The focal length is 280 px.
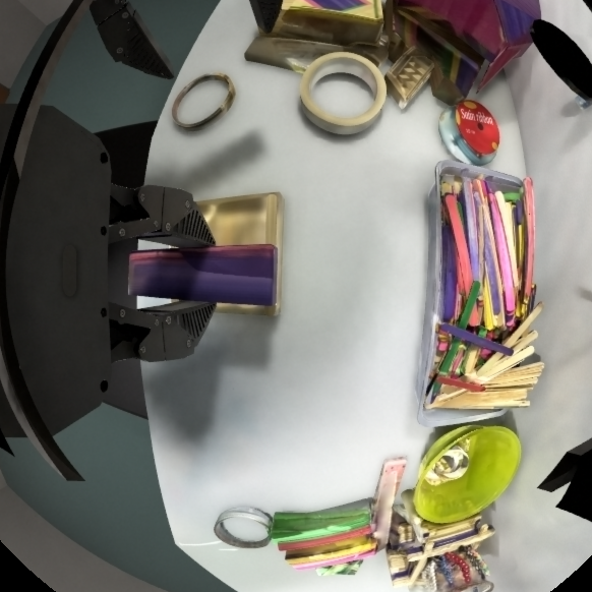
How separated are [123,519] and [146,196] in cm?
157.3

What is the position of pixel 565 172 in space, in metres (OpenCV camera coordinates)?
(0.278, -0.118, 0.172)

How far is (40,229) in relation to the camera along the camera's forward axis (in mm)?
45

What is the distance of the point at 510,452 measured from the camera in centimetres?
22.0

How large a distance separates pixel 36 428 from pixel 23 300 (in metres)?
0.06

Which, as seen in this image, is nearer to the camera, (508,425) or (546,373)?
(546,373)

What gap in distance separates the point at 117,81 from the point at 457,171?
1280mm

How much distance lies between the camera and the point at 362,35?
21.7 cm

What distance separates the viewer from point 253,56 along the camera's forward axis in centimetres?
25.1

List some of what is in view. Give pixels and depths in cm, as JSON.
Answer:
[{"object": "green plastic bowl", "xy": [483, 472], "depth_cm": 24.7}]

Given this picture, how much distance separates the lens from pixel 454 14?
0.472ft

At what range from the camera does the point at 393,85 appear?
0.768 ft

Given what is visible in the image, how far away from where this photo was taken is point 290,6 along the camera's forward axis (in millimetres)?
194

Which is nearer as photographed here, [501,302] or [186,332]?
[186,332]

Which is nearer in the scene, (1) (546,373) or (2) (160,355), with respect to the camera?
(2) (160,355)

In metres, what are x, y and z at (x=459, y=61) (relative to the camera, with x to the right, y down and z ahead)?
(0.191, -0.267, 0.203)

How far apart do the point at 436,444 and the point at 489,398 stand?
74 mm

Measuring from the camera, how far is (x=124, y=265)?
1.407ft
